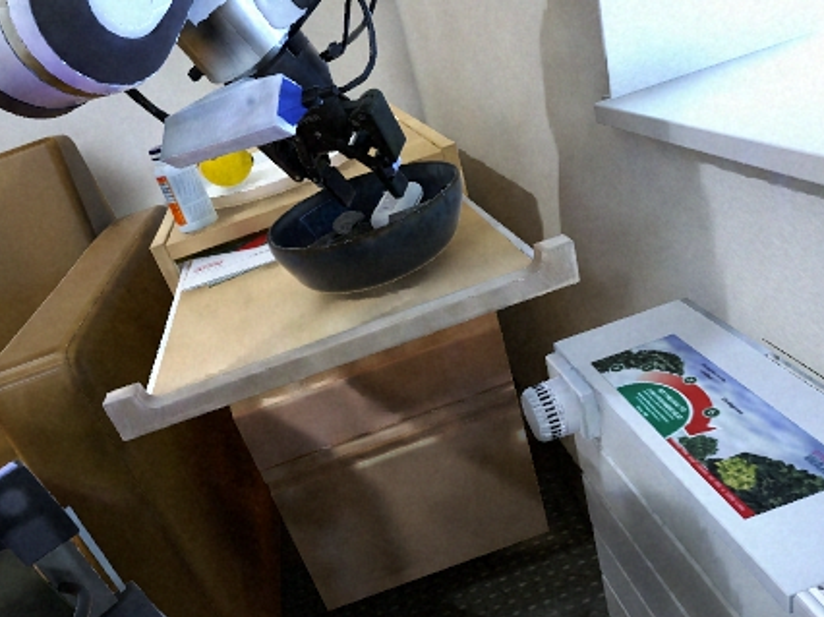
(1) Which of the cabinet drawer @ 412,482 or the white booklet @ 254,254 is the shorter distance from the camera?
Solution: the white booklet
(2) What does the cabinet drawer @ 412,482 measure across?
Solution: approx. 380 millimeters
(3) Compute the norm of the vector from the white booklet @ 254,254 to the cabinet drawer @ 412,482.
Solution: approx. 429 millimeters
